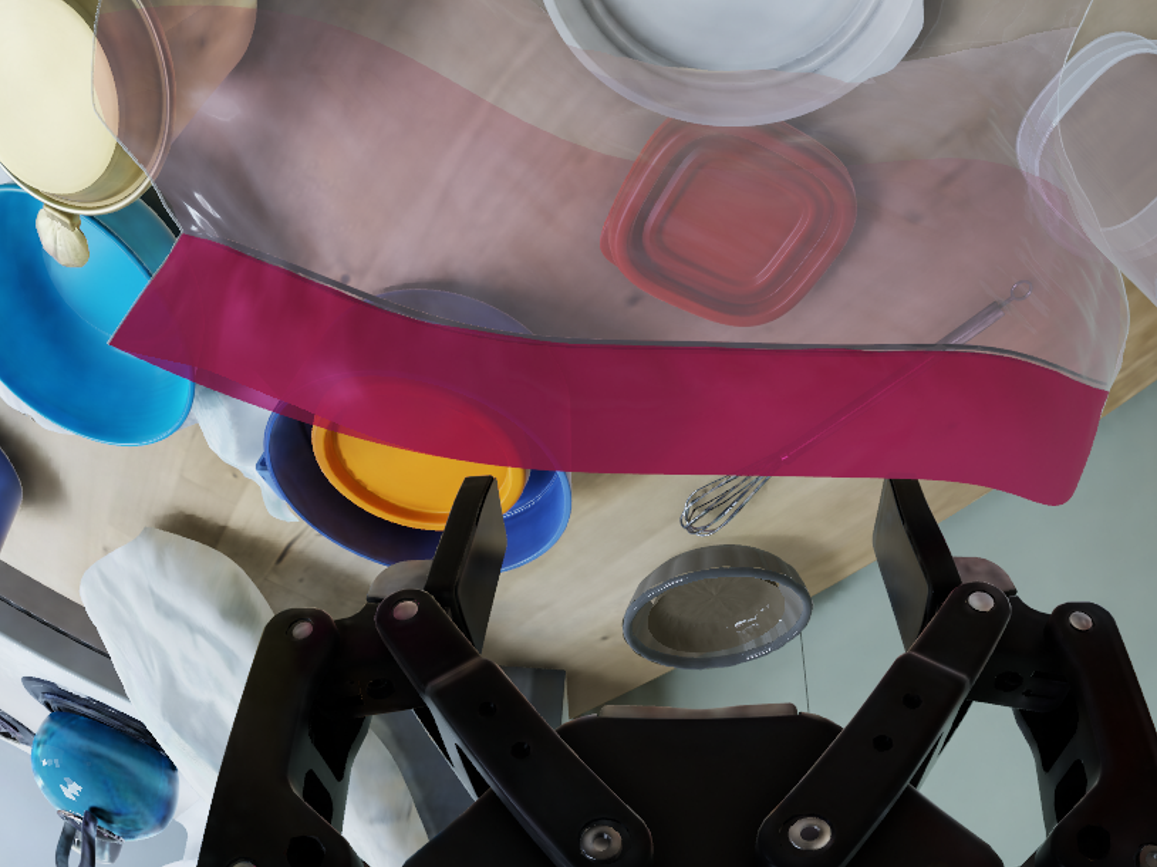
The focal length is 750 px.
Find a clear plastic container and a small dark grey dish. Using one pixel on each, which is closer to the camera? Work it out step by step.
Clear plastic container: pixel (1107, 114), depth ≈ 16.7 cm
Small dark grey dish: pixel (751, 618), depth ≈ 37.4 cm
Comparison: 16.7 < 37.4
Closer: clear plastic container
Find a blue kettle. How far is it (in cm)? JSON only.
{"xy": [63, 751], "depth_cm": 54.3}
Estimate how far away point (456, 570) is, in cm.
13.2
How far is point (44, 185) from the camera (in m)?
0.130
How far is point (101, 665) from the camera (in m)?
0.549
